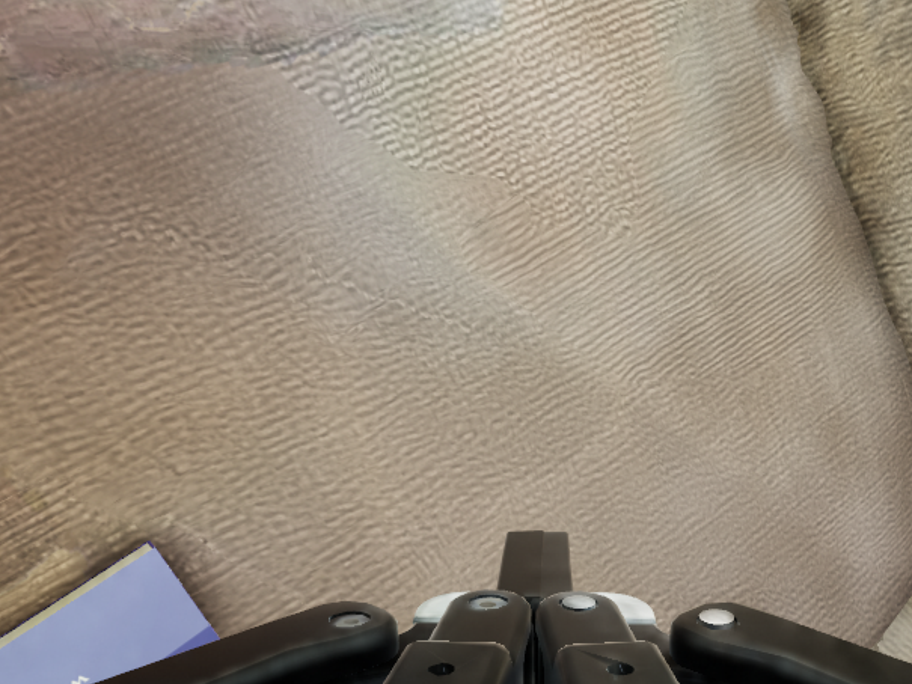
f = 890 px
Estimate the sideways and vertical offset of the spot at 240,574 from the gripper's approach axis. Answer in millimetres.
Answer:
Move 101 mm left and 43 mm down.
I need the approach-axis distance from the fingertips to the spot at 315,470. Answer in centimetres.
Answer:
Around 13.6 cm to go.
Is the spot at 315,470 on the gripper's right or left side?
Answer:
Left for the spot at 315,470.
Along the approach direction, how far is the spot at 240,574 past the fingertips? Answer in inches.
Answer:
5.0 in or so.
